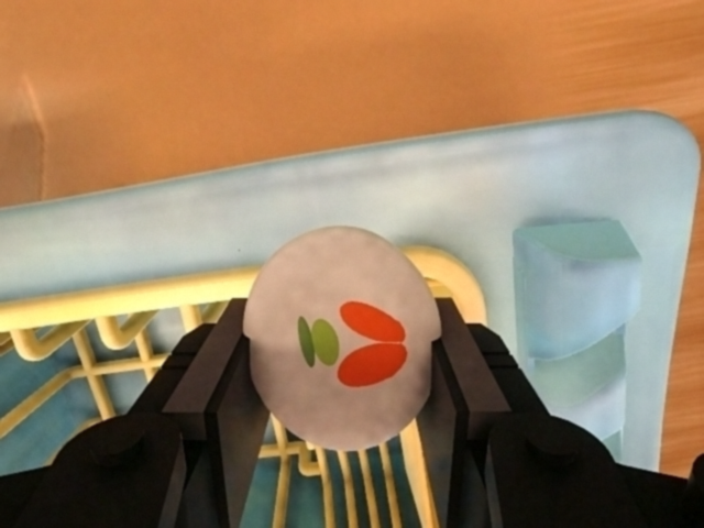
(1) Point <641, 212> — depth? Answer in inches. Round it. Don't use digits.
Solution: five inches
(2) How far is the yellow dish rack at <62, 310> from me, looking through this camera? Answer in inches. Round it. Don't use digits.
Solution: five inches
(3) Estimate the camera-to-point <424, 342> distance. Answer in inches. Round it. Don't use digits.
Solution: three inches
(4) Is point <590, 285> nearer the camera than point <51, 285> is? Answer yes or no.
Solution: yes
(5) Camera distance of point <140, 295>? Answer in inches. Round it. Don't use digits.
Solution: five inches
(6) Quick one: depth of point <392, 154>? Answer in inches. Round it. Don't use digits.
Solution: five inches
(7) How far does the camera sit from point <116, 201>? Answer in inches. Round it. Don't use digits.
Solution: five inches
